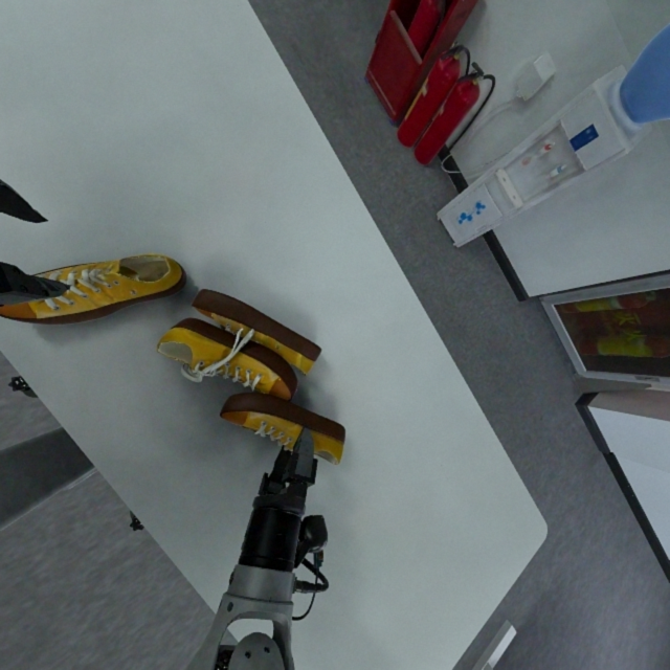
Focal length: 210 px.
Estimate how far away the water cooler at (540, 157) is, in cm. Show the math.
Actual size ≈ 27.9 cm
Edge pixels: (525, 139), (565, 187)
Size in the image = √((565 − 525)² + (187 − 139)²) = 62 px
Distance from the camera = focal length × actual size / size in the image = 210 × 27.9 / 62 = 94.5 cm
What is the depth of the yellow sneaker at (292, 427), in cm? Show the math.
Actual size ≈ 22.5 cm
Edge pixels: (227, 399), (343, 450)
Size in the image = √((343 − 227)² + (450 − 399)²) = 127 px
Distance from the camera = focal length × actual size / size in the image = 210 × 22.5 / 127 = 37.2 cm
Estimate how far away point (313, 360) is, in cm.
40.7
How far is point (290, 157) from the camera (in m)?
0.471
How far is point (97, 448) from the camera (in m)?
0.356
